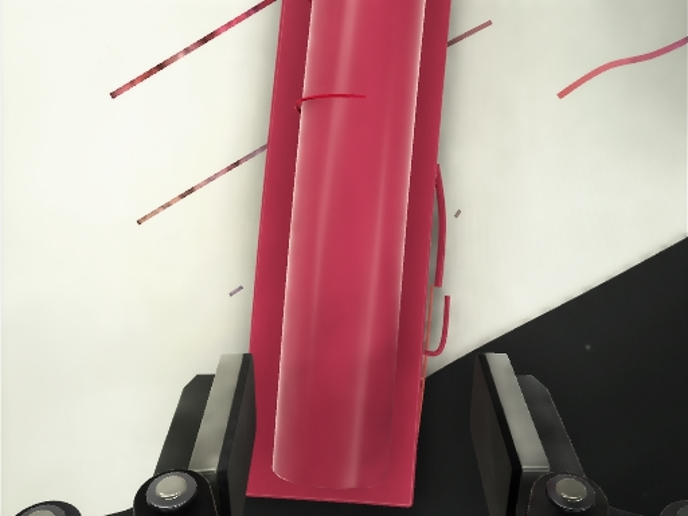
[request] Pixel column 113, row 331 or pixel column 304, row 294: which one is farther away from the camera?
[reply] Pixel column 113, row 331.
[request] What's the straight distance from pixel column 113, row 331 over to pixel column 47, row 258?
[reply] 26 mm.
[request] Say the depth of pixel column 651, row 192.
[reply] 190 mm.
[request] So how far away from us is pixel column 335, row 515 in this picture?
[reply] 185 mm.
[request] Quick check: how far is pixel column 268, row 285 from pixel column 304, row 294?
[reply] 24 mm.
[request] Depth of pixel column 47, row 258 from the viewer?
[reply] 189 mm.
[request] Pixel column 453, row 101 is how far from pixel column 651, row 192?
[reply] 58 mm.
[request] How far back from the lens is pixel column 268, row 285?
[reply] 182 mm.
